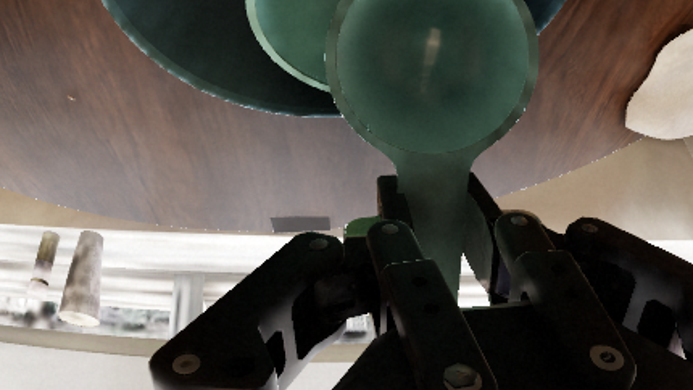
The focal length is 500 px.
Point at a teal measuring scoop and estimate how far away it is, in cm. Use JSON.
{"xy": [410, 47], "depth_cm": 16.2}
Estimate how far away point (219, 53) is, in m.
0.201
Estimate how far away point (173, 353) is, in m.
0.086
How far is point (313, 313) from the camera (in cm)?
12.4
